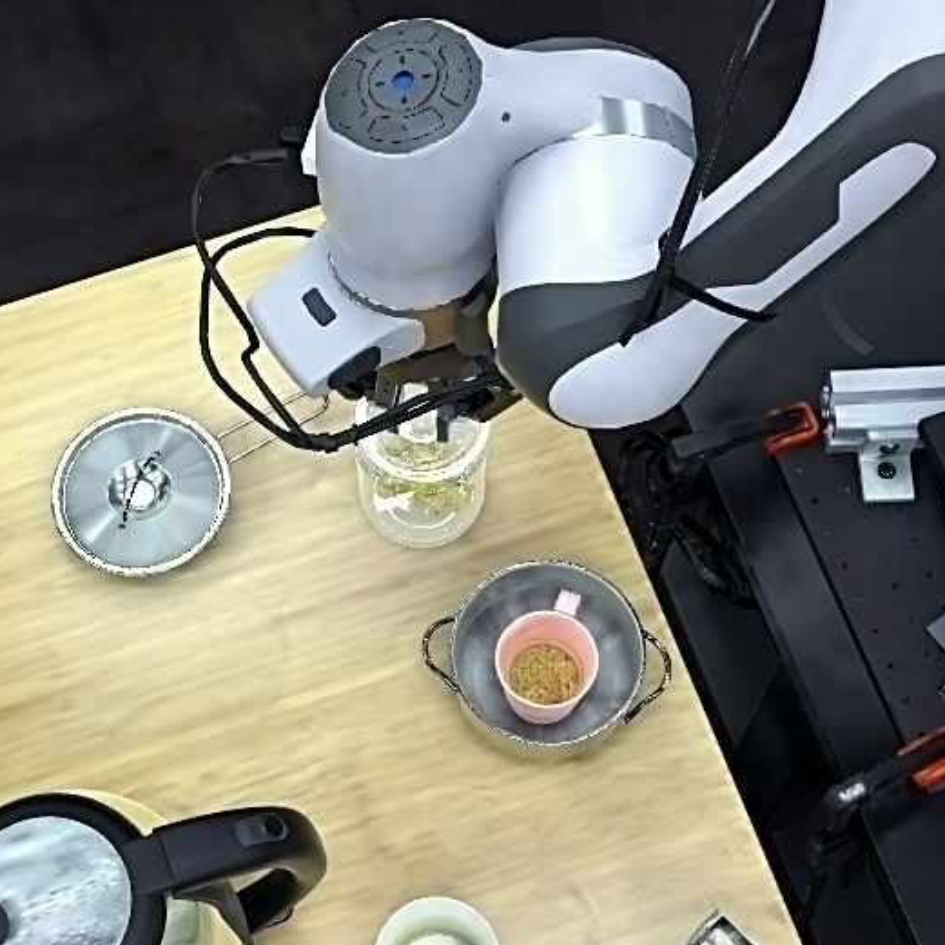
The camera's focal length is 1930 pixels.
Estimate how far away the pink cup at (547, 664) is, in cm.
119.7
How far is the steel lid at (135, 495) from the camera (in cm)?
130.8
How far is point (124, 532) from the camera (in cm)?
127.6
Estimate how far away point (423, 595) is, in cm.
127.2
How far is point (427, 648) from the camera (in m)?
1.213
